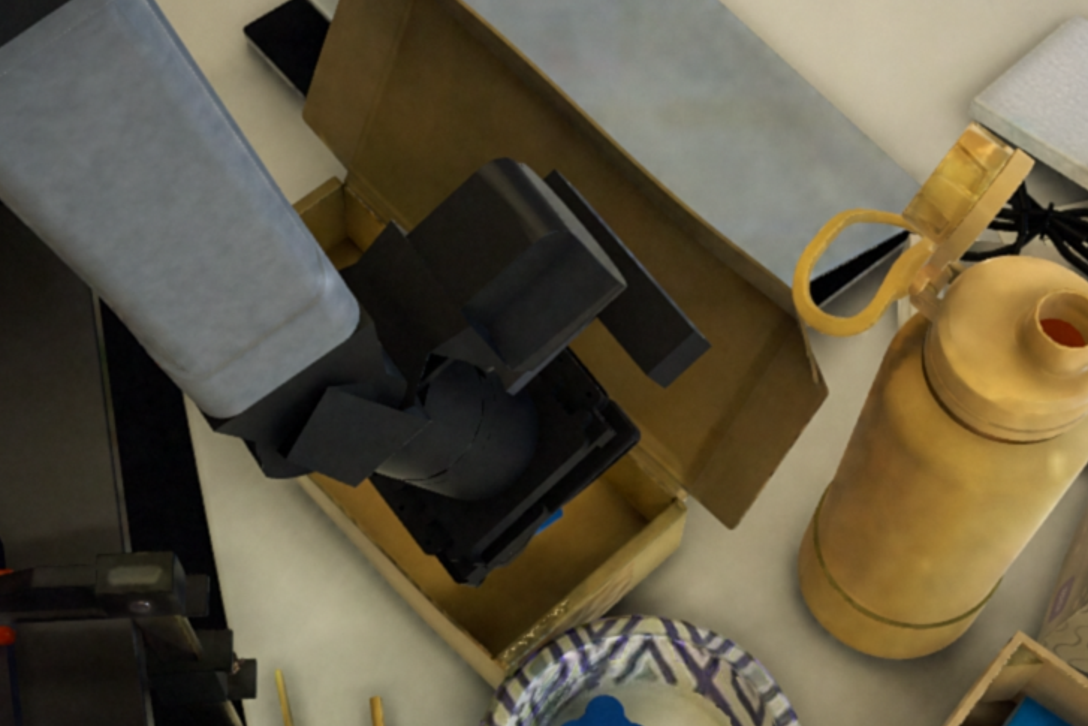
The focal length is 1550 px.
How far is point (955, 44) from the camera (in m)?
0.926
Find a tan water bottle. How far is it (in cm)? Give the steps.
Position in the image: (892, 505)
Endpoints: (842, 456), (1029, 540)
Apparent span = √((1029 - 842)² + (540 - 456)²) = 205 px
Physical span ≈ 8.6 cm
Depth = focal length × physical span / apparent span = 1550 × 8.6 / 205 = 65.0 cm
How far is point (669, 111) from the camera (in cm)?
83.6
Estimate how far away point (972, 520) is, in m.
0.620
